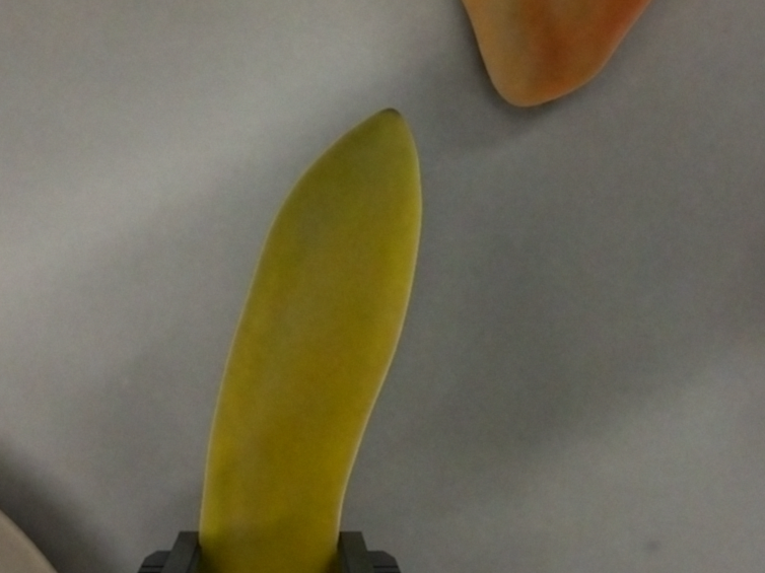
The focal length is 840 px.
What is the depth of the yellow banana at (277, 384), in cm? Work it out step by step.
True size ≈ 3.2 cm
Endpoints: (224, 373), (373, 404)
Size in pixels = √((373 - 224)² + (404 - 373)²) = 152 px
Distance from the camera = focal length × true size / size in pixels = 840 × 3.2 / 152 = 17.7 cm
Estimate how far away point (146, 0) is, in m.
0.23
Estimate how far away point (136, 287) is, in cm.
24.5
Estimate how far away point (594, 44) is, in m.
0.21
